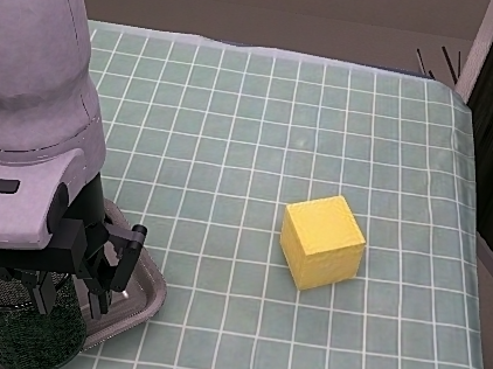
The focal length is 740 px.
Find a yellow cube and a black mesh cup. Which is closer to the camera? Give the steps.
Yellow cube: pixel (305, 243), depth ≈ 80.2 cm
Black mesh cup: pixel (44, 356), depth ≈ 72.0 cm
Comparison: 72.0 < 80.2
Closer to the camera: black mesh cup
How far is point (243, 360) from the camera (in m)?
0.768
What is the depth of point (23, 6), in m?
0.406
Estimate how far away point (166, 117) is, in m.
1.007
